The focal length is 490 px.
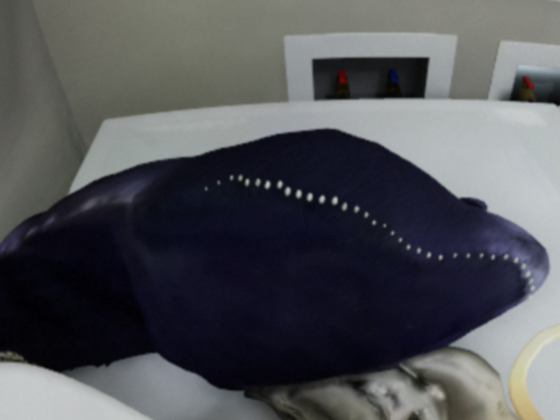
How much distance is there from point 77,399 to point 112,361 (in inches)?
10.82

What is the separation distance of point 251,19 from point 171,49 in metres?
0.14

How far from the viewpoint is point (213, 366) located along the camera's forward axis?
0.35 metres

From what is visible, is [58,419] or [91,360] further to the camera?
[91,360]

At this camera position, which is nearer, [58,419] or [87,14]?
[58,419]

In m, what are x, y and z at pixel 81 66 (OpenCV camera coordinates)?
(-0.346, -0.252, 0.777)

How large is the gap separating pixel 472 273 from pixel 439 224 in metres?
0.04

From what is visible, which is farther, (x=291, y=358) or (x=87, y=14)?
(x=87, y=14)

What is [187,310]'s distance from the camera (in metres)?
0.33

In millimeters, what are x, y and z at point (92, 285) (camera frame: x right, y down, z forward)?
(-153, 57, 371)

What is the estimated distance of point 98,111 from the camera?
845 millimetres

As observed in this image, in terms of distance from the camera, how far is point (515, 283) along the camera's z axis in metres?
0.35

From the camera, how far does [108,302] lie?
400 millimetres

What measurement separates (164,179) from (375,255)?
169 millimetres

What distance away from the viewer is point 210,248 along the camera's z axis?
32.9 cm

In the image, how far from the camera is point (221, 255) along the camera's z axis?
0.33 metres

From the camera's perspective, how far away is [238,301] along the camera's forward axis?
32.6cm

